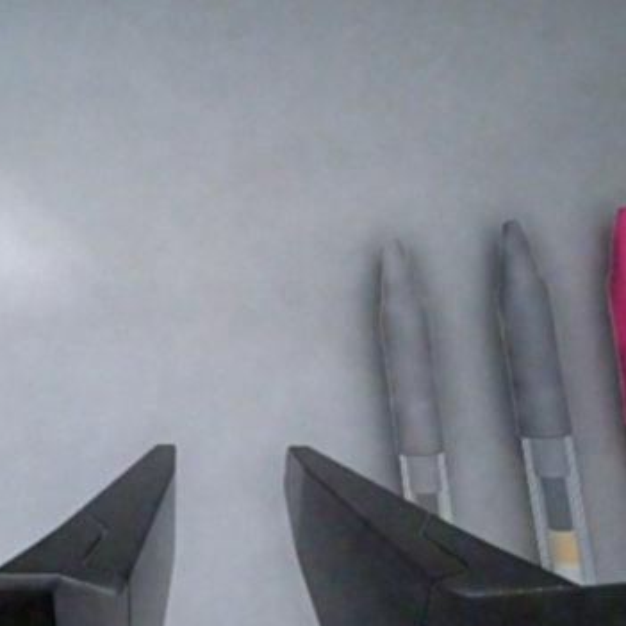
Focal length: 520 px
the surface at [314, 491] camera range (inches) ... 3
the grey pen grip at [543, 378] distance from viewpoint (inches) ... 6
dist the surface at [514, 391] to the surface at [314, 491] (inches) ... 3
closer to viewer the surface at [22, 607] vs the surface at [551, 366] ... surface at [22, 607]
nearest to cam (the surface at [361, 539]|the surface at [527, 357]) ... surface at [361, 539]
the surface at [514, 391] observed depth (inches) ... 6
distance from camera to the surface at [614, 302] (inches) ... 7
